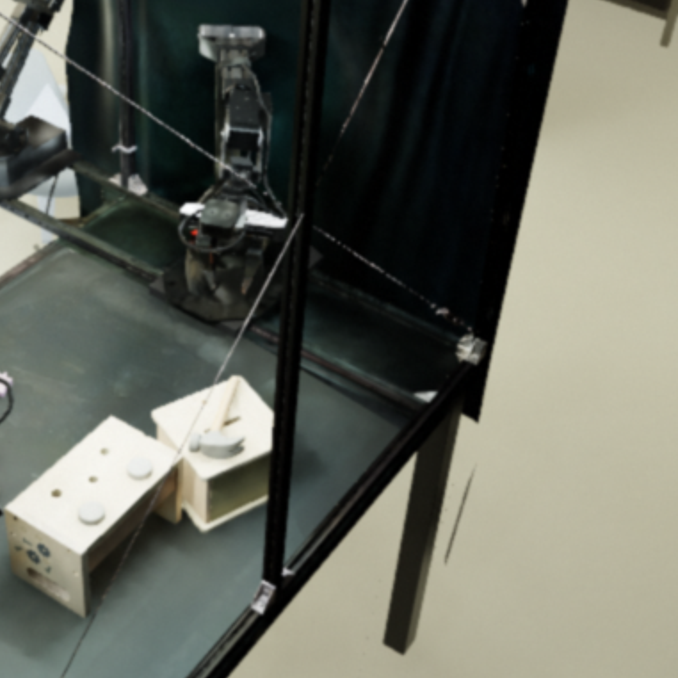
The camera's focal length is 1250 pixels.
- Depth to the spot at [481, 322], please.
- 2.04 m
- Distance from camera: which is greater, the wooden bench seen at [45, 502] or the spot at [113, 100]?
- The spot at [113, 100]
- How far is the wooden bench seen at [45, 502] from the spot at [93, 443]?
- 0.12 m
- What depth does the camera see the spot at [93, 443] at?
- 1.70 m
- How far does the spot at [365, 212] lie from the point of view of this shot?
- 2.07 m
